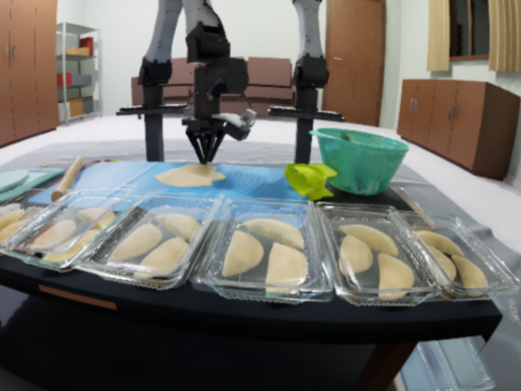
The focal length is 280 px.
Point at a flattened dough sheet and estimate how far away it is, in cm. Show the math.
Location: (193, 177)
Edge pixels: (155, 175), (223, 175)
Apparent size = 223 − 155 = 68 px
Real size ≈ 14.0 cm
Distance from the camera = focal length × real size / apparent size = 280 × 14.0 / 68 = 57.6 cm
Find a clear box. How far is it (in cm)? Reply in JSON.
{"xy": [175, 223], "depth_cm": 32.8}
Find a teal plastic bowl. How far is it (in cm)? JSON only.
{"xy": [357, 171], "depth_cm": 44.9}
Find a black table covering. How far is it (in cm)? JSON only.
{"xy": [402, 321], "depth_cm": 21.1}
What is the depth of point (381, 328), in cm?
21.5
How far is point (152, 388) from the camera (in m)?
0.383
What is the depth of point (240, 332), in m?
0.234
